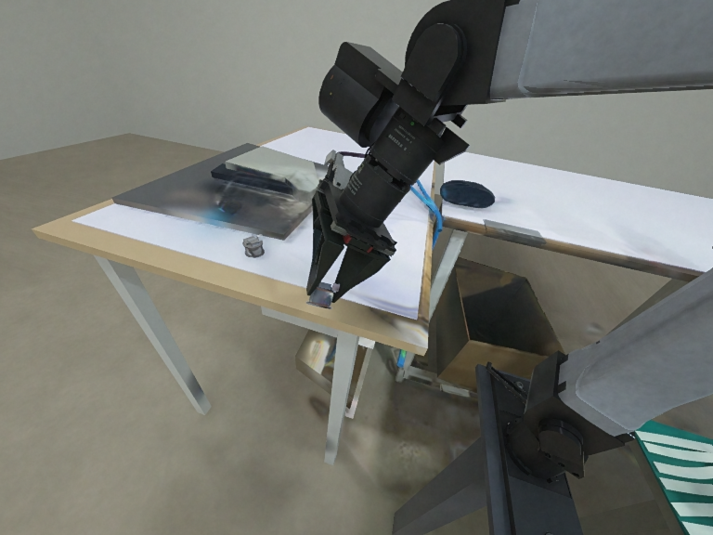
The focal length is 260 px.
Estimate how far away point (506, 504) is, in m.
0.298
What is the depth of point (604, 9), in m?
0.136
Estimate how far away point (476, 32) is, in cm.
16.2
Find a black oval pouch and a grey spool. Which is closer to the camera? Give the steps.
Black oval pouch: at (483, 197), depth: about 63.7 cm
Grey spool: at (326, 293), depth: about 29.1 cm
Compare the depths: 29.1 < 63.7
Closer: grey spool
